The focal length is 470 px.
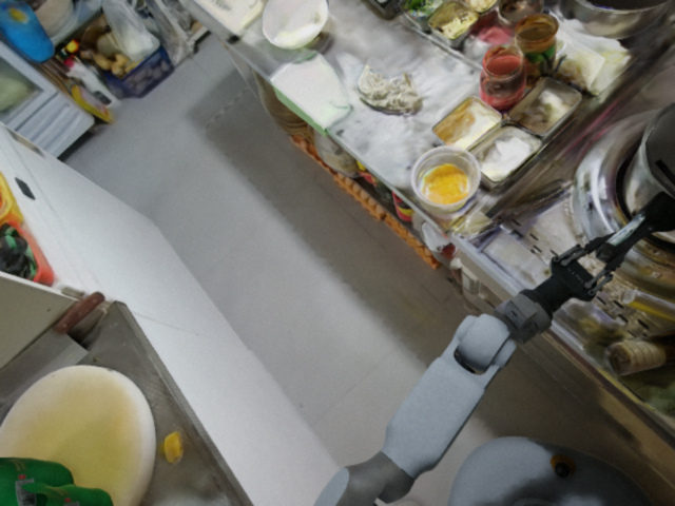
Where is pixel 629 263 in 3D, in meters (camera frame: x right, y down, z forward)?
(0.586, 0.020, 0.953)

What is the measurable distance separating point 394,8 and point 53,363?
1.240m

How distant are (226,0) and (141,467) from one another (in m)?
1.319

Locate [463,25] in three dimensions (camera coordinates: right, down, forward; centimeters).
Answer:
(31.5, -56.9, 118.7)

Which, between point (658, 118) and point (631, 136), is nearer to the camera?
point (658, 118)

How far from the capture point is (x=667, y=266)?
917 millimetres

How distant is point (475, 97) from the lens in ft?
3.605

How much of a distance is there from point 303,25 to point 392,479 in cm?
119.8

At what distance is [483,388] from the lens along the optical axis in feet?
2.523

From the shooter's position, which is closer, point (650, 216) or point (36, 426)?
point (650, 216)

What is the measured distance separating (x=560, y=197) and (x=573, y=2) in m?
0.440

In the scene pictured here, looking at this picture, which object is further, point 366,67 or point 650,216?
point 366,67

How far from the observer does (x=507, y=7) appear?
3.968 feet

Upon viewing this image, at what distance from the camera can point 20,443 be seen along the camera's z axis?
103.6 centimetres

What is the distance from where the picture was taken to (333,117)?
1.234m

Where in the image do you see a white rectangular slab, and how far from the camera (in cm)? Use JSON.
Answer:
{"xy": [312, 97], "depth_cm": 127.2}

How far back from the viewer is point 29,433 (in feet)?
3.408

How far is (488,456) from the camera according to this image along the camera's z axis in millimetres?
1364
